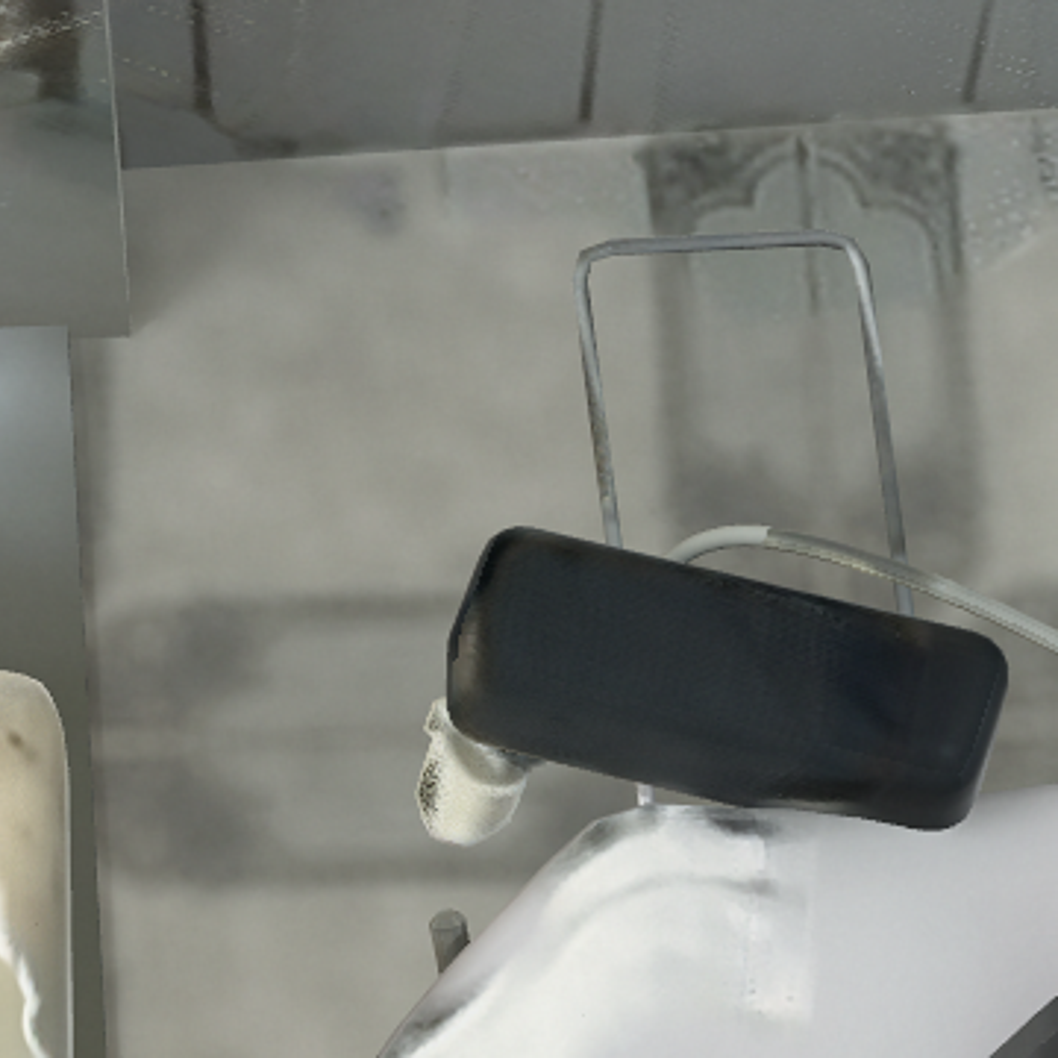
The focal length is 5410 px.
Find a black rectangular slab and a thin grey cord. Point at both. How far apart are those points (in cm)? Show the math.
Black rectangular slab: at (586, 615), depth ≈ 121.4 cm
Thin grey cord: at (844, 553), depth ≈ 120.9 cm
Difference across the image ≈ 5.9 cm
Depth difference = 121.4 − 120.9 = 0.5 cm
Distance = √(difference across the image² + depth difference²) = √(5.9² + 0.5²) = 5.9 cm
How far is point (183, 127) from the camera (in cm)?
236.1
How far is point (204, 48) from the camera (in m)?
2.305
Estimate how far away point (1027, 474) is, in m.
2.298
